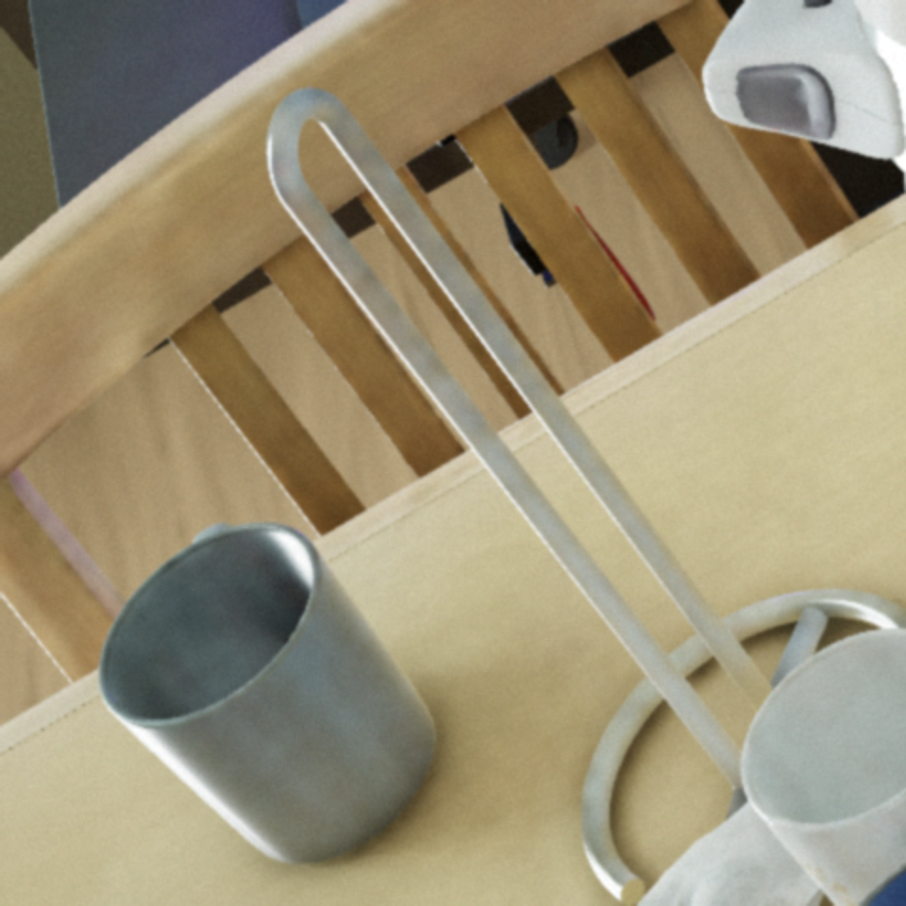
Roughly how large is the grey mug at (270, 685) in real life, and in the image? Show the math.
Actual span ≈ 12.1 cm
Edge pixels: (155, 570), (399, 815)
Span in pixels = √((399 - 155)² + (815 - 570)²) = 346 px
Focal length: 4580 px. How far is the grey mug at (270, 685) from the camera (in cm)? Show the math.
Depth = focal length · actual span / span in pixels = 4580 · 12.1 / 346 = 160.2 cm
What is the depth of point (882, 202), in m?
1.997
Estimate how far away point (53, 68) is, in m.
2.018
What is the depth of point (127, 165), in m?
1.758
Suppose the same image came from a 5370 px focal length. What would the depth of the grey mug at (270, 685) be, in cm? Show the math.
Depth = focal length · actual span / span in pixels = 5370 · 12.1 / 346 = 187.8 cm
